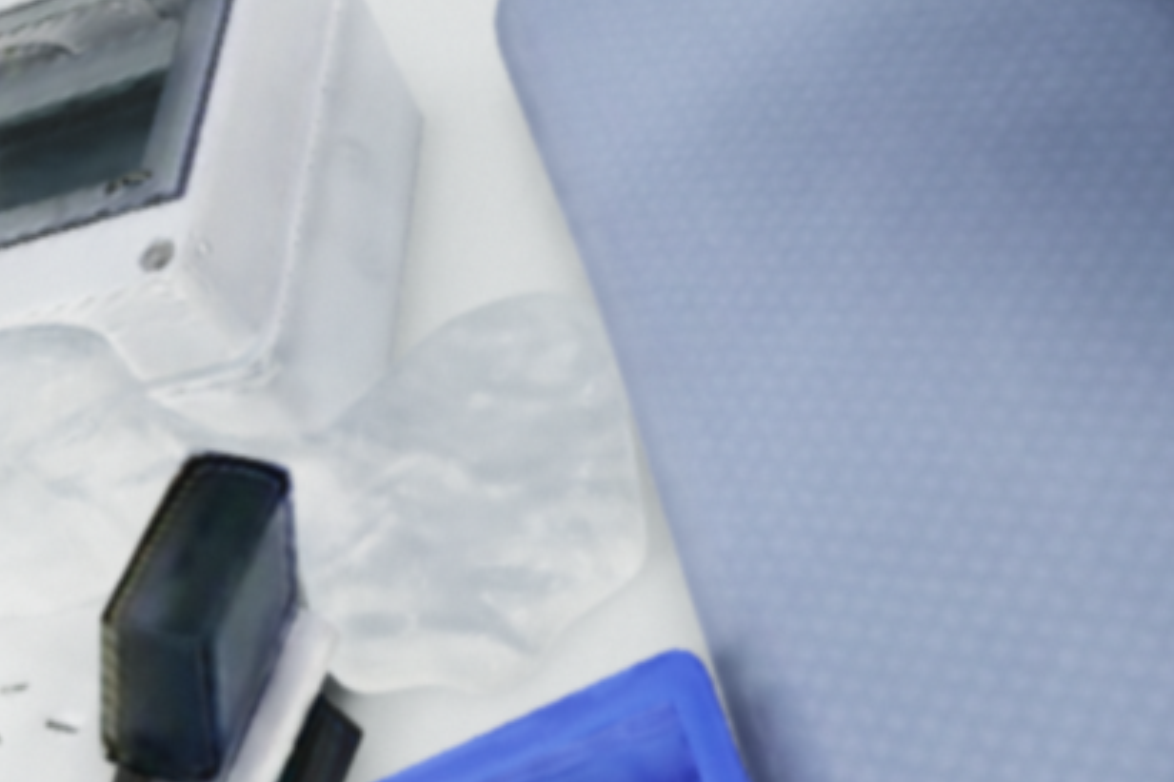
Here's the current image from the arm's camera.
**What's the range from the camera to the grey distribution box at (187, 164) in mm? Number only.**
425

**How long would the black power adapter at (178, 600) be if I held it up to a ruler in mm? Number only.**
71

